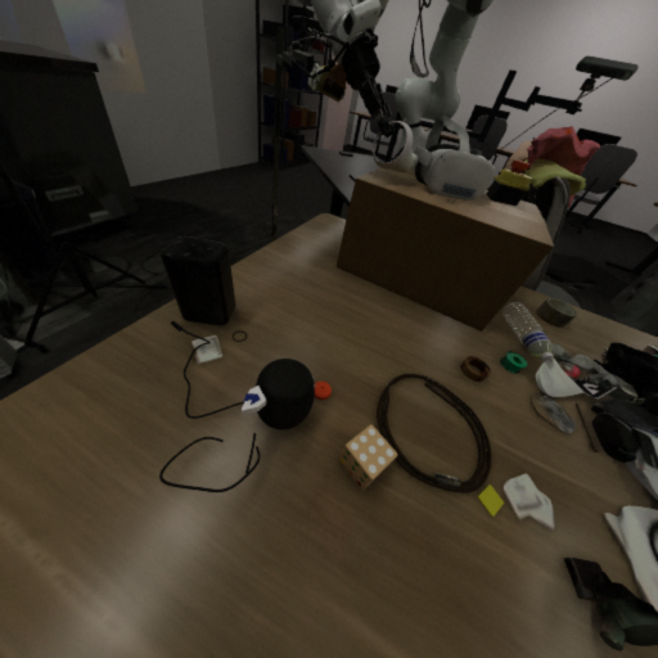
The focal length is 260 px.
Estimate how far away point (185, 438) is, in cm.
39.9
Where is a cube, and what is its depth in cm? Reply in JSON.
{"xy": [361, 447], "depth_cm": 38.1}
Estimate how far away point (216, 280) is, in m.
0.485
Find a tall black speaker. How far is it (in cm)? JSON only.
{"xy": [211, 278], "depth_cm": 47.7}
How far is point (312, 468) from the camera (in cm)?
40.1
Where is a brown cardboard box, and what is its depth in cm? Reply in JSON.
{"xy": [383, 244], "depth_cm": 71.6}
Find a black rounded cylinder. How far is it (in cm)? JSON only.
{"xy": [285, 387], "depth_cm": 37.6}
